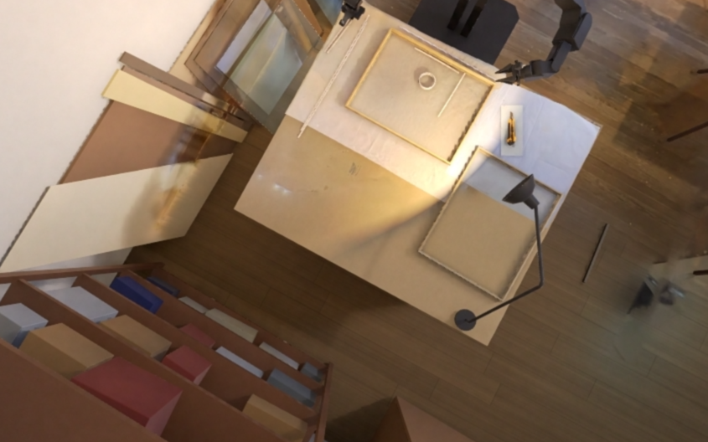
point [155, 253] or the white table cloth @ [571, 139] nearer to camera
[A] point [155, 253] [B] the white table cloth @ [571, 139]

B

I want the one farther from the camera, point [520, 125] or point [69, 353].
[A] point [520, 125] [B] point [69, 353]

A

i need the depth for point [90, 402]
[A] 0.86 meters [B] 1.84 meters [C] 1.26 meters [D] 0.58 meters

C

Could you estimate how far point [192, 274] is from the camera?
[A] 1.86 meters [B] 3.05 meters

B

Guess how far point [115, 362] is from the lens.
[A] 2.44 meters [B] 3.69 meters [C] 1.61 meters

C

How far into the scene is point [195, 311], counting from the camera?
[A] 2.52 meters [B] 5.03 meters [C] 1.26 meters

A

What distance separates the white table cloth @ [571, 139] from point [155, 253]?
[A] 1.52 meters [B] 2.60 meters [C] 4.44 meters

B

